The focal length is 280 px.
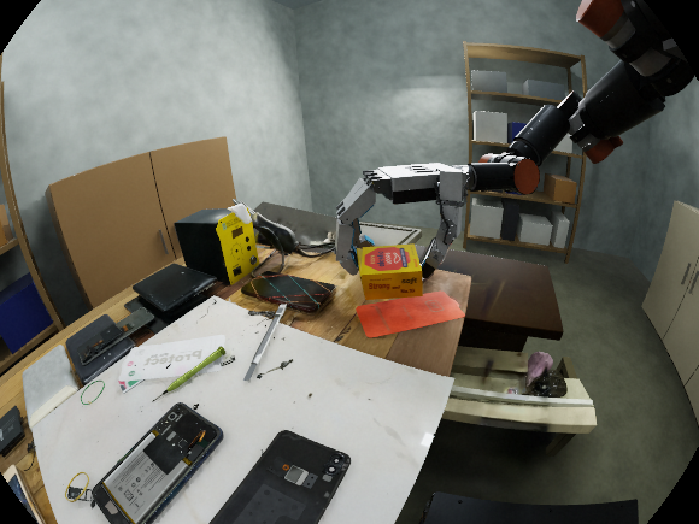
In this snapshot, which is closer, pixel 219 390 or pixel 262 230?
pixel 219 390

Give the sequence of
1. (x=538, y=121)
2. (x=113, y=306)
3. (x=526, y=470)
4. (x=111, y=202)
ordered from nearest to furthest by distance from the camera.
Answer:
1. (x=538, y=121)
2. (x=113, y=306)
3. (x=526, y=470)
4. (x=111, y=202)

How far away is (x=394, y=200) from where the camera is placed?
1.203ft

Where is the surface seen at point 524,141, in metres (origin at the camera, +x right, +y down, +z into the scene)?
(0.344, -0.235, 0.429)

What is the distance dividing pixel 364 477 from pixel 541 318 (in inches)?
25.38

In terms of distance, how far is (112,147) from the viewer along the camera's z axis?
45.16 inches

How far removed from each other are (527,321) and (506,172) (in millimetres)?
411

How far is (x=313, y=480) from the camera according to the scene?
17.6 centimetres

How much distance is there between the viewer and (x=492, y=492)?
24.16 inches

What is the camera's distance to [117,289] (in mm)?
993

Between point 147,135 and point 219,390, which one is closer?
point 219,390

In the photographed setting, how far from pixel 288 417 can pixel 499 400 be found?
29.06 inches

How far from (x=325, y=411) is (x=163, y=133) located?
204.1cm

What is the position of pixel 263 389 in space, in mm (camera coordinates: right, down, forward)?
(-93, 139, 268)

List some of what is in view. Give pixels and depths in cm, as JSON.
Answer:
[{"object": "large white board", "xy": [321, 395], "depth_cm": 26.1}, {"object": "orange card", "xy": [412, 315], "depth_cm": 39.5}, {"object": "black phone back cover", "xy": [297, 483], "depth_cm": 17.2}, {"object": "yellow rubber band box", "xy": [386, 262], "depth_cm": 39.1}]

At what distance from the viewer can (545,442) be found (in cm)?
72.1

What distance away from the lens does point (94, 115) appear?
964 millimetres

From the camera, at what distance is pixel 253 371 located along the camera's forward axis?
11.52 inches
